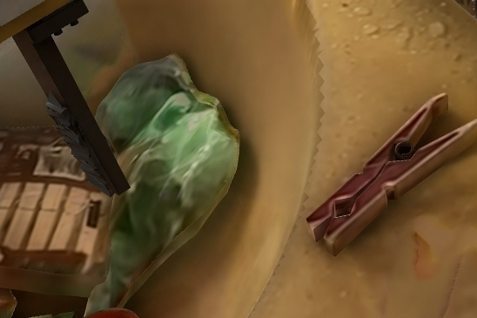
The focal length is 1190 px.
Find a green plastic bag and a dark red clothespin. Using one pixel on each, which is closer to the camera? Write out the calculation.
Green plastic bag: pixel (165, 200), depth ~ 57.9 cm
Dark red clothespin: pixel (366, 193), depth ~ 41.8 cm
Depths: 41.8 < 57.9
Closer to the camera: dark red clothespin
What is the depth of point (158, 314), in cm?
59.8
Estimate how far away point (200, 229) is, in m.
0.60
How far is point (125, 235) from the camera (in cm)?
59.2
